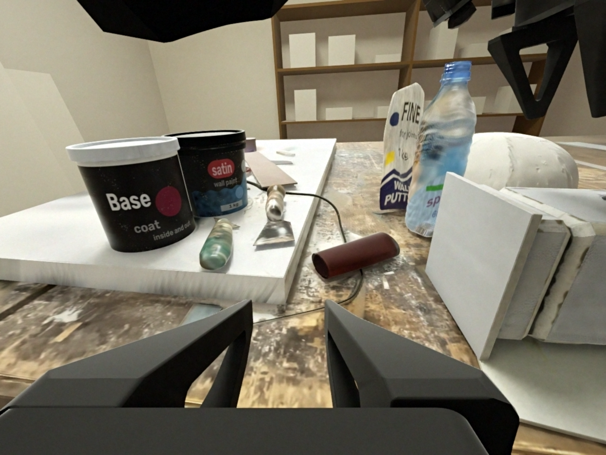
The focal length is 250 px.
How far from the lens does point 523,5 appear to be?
0.608ft

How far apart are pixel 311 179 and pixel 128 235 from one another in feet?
1.261

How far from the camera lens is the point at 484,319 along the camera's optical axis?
0.631ft

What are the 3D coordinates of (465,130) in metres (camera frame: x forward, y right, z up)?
(0.314, 0.202, 0.121)

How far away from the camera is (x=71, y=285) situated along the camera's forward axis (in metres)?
0.306

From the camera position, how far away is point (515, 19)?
0.636 feet

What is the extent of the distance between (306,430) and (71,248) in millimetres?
413

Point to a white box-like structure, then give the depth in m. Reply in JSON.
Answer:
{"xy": [540, 248], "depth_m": 0.166}

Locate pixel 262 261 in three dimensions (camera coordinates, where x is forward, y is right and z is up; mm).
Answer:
(276, -45, -38)

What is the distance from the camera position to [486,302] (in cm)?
19.0

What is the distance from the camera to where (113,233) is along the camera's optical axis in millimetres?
297

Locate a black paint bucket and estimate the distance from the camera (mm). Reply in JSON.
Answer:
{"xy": [159, 196], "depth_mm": 295}

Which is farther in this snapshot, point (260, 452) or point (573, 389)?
point (573, 389)

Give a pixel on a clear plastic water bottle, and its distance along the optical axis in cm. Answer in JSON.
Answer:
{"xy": [438, 148], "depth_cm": 32.7}

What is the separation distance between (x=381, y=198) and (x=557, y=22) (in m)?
0.282

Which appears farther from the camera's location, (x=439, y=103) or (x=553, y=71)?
(x=439, y=103)

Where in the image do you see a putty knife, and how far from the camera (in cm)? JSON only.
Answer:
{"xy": [222, 233], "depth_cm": 29.6}

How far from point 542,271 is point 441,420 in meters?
0.200

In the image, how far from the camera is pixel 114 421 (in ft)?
0.114

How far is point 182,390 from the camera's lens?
0.177 feet

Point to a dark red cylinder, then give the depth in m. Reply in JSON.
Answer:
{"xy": [365, 257], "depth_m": 0.303}

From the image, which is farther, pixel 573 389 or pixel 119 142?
pixel 119 142
